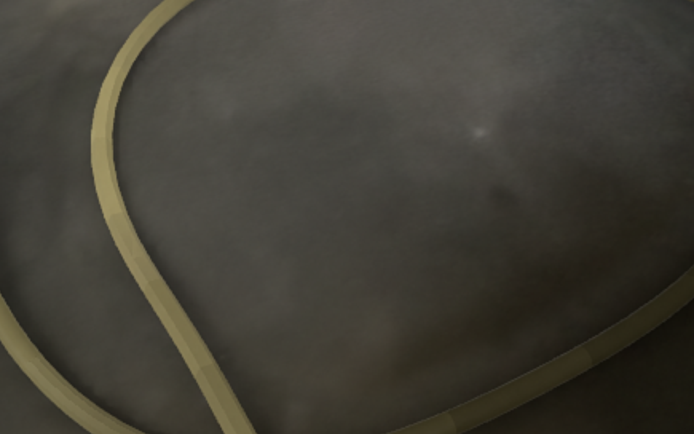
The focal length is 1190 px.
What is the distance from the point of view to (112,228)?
56.3 cm

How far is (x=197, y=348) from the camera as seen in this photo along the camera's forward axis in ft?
1.579

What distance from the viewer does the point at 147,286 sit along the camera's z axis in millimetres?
520

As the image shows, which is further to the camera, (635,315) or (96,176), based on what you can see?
(96,176)

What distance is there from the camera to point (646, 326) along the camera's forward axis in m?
0.493

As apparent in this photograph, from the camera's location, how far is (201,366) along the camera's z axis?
47.3 centimetres

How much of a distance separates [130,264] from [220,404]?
10.8 cm

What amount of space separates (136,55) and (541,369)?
32.2cm

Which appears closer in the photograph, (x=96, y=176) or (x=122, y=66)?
(x=96, y=176)

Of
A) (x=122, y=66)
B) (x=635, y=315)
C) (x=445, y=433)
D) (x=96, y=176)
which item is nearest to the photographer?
(x=445, y=433)

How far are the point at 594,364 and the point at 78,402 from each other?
0.691 ft

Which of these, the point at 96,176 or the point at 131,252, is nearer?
the point at 131,252

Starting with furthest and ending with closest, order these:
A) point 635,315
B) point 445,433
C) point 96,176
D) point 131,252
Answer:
1. point 96,176
2. point 131,252
3. point 635,315
4. point 445,433

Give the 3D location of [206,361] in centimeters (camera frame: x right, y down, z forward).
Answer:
(-5.6, 5.8, 47.5)

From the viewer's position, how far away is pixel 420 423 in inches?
18.13

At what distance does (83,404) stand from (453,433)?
0.491 ft

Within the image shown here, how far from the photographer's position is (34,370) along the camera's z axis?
493mm

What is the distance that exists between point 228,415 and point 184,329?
0.053 m

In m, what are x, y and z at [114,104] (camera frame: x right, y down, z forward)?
(-0.126, -0.061, 0.641)

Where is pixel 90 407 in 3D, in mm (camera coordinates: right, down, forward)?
(-104, 77, 478)

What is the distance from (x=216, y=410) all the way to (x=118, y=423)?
4.3 cm

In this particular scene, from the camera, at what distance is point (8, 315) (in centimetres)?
51.5

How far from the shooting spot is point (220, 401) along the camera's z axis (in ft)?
1.504
